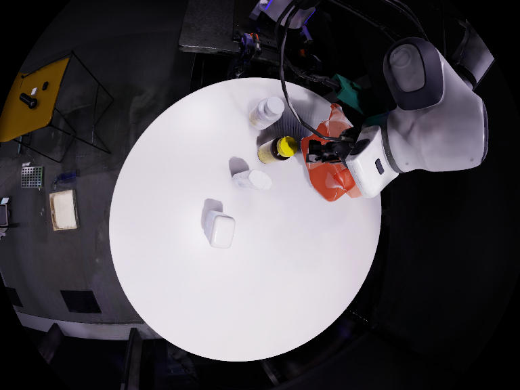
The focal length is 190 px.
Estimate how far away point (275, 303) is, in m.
0.480
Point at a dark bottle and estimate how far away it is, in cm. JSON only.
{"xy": [269, 156], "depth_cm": 38.7}
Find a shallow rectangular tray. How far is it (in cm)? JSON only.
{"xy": [61, 217], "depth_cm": 88.8}
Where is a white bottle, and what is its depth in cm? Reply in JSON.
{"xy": [255, 114], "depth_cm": 37.9}
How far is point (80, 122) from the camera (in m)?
0.928
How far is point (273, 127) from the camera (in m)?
0.452
